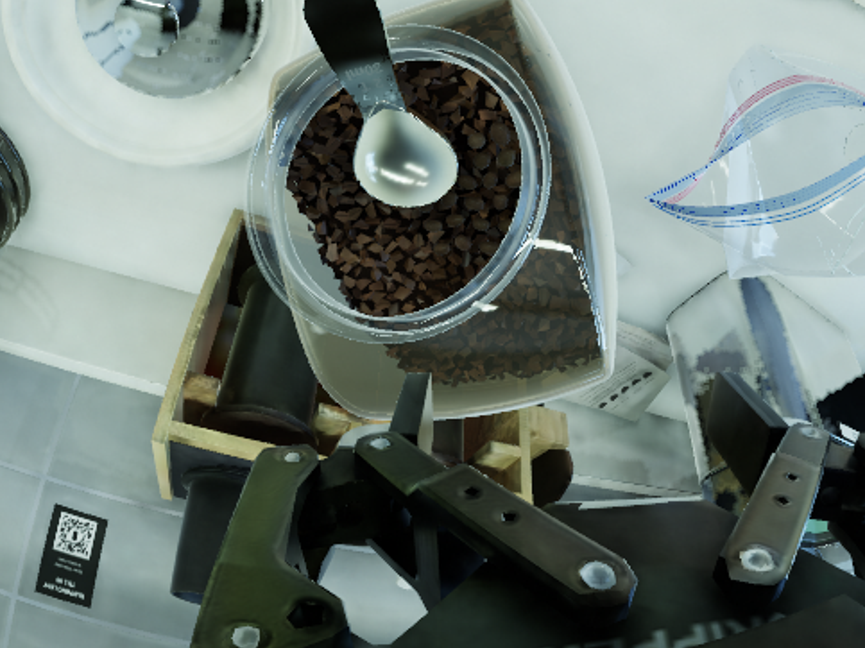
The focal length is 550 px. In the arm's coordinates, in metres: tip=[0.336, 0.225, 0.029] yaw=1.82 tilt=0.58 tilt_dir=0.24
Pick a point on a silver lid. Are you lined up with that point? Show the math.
Silver lid: at (163, 36)
Going straight down, the gripper lands at: (556, 273)
Gap right in the image ≈ -0.199 m
Gap up in the image ≈ 0.058 m
Image right, in the arm's axes = (cos(yaw), sin(yaw)) = (cos(1.82), sin(1.82)) = (-0.247, 0.969)
Image up, in the arm's axes = (-sin(yaw), cos(yaw)) = (-0.969, -0.247)
Move = gap right · image right + gap up · image up = -0.199 · (-0.247, 0.969) + 0.058 · (-0.969, -0.247) = (-0.007, -0.207) m
New position = tip + move = (0.336, 0.225) + (-0.007, -0.207) = (0.329, 0.018) m
Length of the move = √((-0.007)² + (-0.207)²) = 0.207 m
Lined up (within 0.02 m)? 0.207 ≥ 0.02, so no
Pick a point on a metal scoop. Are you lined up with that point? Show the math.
Metal scoop: at (398, 138)
Going straight down, the gripper lands at: (556, 273)
Gap right in the image ≈ -0.066 m
Gap up in the image ≈ 0.005 m
Image right, in the arm's axes = (cos(yaw), sin(yaw)) = (cos(1.82), sin(1.82)) = (-0.247, 0.969)
Image up, in the arm's axes = (-sin(yaw), cos(yaw)) = (-0.969, -0.247)
Move = gap right · image right + gap up · image up = -0.066 · (-0.247, 0.969) + 0.005 · (-0.969, -0.247) = (0.011, -0.065) m
New position = tip + move = (0.336, 0.225) + (0.011, -0.065) = (0.347, 0.160) m
Length of the move = √(0.011² + (-0.065)²) = 0.066 m
Lined up (within 0.02 m)? 0.066 ≥ 0.02, so no
